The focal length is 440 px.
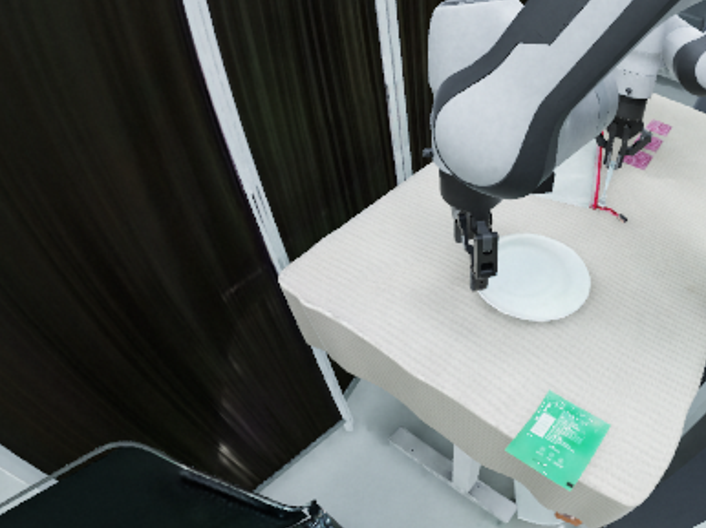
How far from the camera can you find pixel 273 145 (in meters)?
0.683

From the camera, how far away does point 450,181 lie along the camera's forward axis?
44.3cm

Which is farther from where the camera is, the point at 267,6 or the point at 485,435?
the point at 267,6

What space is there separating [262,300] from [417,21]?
725mm

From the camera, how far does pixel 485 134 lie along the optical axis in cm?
25.8

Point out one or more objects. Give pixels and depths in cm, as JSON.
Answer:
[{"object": "trolley", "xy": [103, 527], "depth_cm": 53.0}, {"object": "green packet", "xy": [566, 443], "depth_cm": 39.6}, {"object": "white plate", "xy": [524, 265], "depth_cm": 59.3}]

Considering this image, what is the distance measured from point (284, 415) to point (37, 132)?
0.799 m

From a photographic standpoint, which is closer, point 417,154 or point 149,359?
point 149,359

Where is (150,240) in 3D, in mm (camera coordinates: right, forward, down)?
(-286, 575, -38)

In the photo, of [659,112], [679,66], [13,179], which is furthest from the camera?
[659,112]

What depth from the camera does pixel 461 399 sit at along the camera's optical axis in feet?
1.535

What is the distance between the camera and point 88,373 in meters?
0.585

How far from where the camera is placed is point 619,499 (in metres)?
0.342

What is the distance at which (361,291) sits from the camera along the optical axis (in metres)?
0.615

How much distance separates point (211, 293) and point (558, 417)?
545 millimetres

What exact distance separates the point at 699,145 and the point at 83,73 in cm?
120.9

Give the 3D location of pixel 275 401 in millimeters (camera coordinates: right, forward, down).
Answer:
(-180, 937, 301)

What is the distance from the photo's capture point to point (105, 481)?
53.1 cm
